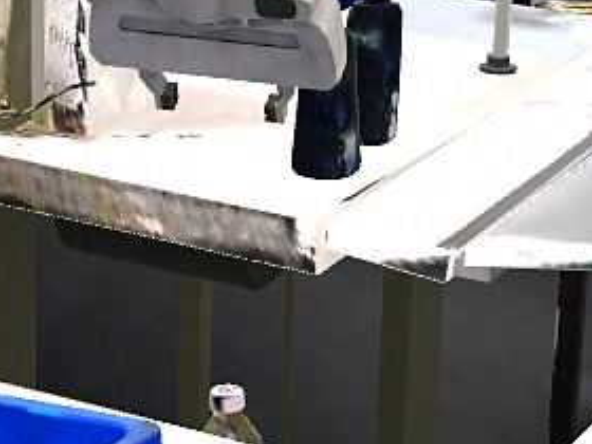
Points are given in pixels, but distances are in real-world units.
Question: Say how far the point at [333, 174] is from the point at [37, 119].
Answer: 0.32 metres

Question: How far back from the lens is the point at [343, 170]?
Answer: 2.19 metres

Question: Please report the distance between the lens and the point at [102, 56].
Answer: 1.90 metres

Question: Give an estimate of the distance between the point at [66, 81] and the point at [43, 113].
Answer: 0.05 metres

